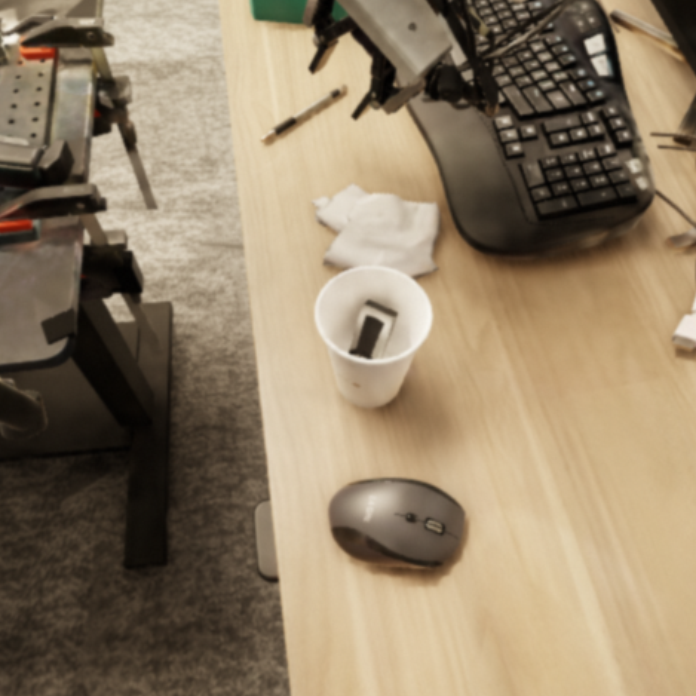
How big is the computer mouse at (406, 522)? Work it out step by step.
Actual size ≈ 10.5 cm
Edges: (328, 518), (462, 526)
Size in pixels = √((462 − 328)² + (526 − 518)²) = 134 px
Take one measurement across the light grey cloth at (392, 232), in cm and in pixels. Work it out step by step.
Actual size ≈ 12.5 cm
Edges: (316, 221), (436, 239)
Size in pixels = √((436 − 316)² + (239 − 221)²) = 121 px
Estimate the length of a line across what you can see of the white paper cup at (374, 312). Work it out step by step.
Actual size ≈ 11.0 cm
Edges: (337, 384), (397, 270)
Size in pixels = √((397 − 337)² + (384 − 270)²) = 129 px
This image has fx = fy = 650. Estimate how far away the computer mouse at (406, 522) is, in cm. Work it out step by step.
Distance = focal length × actual size ÷ size in pixels = 650 × 10.5 ÷ 134 = 50.9 cm
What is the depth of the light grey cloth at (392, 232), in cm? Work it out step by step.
Distance = focal length × actual size ÷ size in pixels = 650 × 12.5 ÷ 121 = 67.1 cm
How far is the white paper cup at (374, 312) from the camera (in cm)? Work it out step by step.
Distance = focal length × actual size ÷ size in pixels = 650 × 11.0 ÷ 129 = 55.4 cm
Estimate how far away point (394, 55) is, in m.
0.47
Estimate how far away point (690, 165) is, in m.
0.73
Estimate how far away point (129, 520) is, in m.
1.22
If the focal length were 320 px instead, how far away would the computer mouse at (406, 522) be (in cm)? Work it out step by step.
Distance = focal length × actual size ÷ size in pixels = 320 × 10.5 ÷ 134 = 25.1 cm
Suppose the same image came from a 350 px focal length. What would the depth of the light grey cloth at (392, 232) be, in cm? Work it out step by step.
Distance = focal length × actual size ÷ size in pixels = 350 × 12.5 ÷ 121 = 36.2 cm
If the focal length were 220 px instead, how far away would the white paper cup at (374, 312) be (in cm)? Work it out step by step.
Distance = focal length × actual size ÷ size in pixels = 220 × 11.0 ÷ 129 = 18.8 cm
